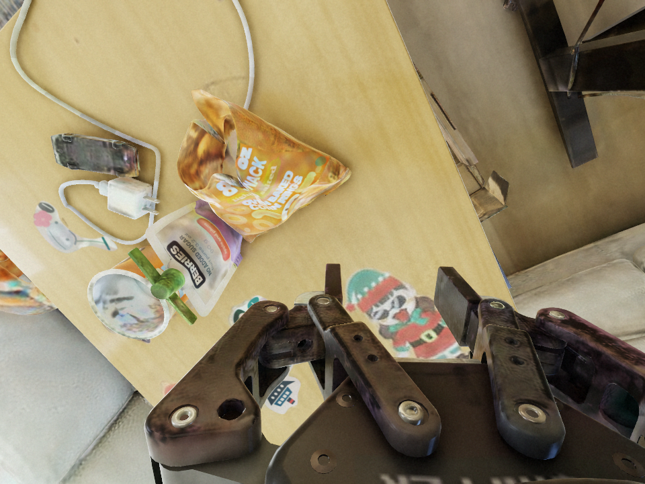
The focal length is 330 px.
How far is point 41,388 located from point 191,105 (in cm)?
128.3

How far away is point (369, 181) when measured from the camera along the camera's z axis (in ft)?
0.996

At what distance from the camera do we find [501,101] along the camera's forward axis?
1114mm

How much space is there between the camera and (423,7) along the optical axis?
3.423 ft

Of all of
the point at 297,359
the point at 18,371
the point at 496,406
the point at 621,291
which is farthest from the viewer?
the point at 18,371

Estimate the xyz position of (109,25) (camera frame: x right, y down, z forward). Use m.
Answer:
(-0.179, -0.182, 0.284)

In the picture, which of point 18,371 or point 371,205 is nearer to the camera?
point 371,205

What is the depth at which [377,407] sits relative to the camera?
0.235 feet

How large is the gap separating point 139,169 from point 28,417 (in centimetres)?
121.1

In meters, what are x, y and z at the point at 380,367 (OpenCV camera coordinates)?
(0.014, 0.031, 0.081)

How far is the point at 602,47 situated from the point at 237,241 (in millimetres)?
851

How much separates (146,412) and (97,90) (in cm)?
139.2

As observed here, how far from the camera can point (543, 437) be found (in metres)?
0.064

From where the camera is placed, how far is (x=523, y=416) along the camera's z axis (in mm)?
69

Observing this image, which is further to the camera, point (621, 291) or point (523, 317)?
point (621, 291)

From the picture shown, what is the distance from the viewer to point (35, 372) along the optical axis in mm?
1109

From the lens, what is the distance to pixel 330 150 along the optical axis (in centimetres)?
29.8
